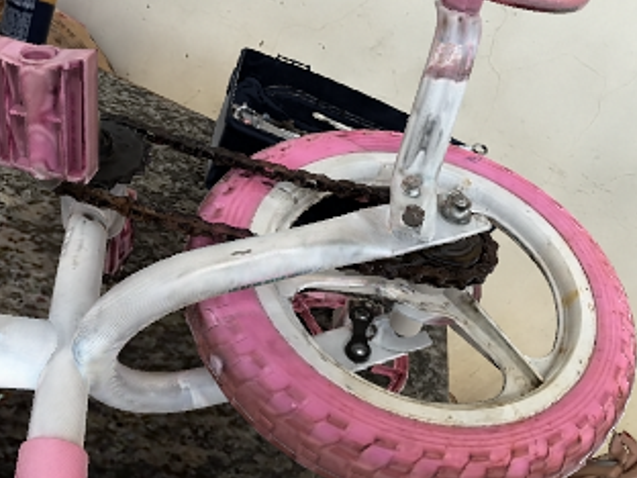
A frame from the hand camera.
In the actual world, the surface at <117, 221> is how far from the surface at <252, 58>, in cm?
Somewhere around 35.2 centimeters.
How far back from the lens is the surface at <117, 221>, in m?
Somewhere near 0.354 meters.
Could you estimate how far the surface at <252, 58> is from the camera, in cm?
Roughly 64.7 centimeters from the viewpoint.
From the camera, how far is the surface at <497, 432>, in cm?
26.7 centimeters or so.
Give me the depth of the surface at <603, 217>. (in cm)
Around 99.6 centimeters.
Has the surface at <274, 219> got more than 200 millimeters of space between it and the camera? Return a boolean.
true
